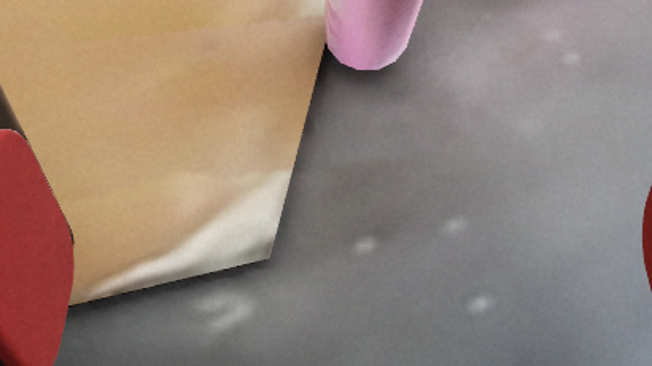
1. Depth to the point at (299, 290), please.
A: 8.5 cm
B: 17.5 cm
B
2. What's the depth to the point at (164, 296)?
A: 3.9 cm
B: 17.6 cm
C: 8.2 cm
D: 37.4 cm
B
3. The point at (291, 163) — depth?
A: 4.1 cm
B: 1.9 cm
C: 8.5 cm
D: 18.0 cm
D
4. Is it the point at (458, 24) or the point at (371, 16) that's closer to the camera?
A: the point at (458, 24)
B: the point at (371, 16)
B
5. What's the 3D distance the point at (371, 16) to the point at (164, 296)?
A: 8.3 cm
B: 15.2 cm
A
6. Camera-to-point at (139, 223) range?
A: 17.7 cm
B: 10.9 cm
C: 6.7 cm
A
